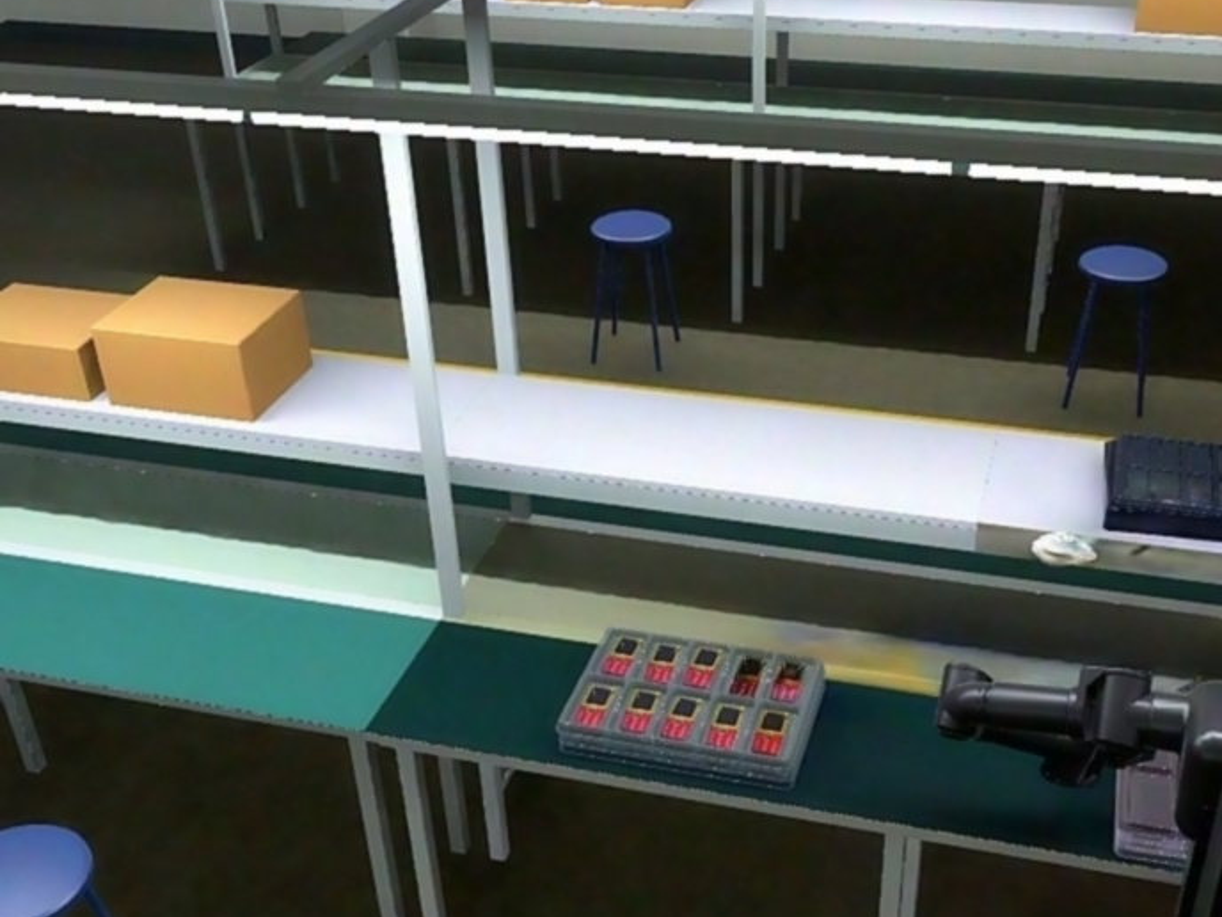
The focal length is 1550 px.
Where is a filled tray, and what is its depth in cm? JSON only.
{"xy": [615, 717], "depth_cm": 318.7}
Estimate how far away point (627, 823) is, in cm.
412.5
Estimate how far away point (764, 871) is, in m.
3.969
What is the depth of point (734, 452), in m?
3.393
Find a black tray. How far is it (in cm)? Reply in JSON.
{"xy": [1205, 489], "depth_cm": 306.1}
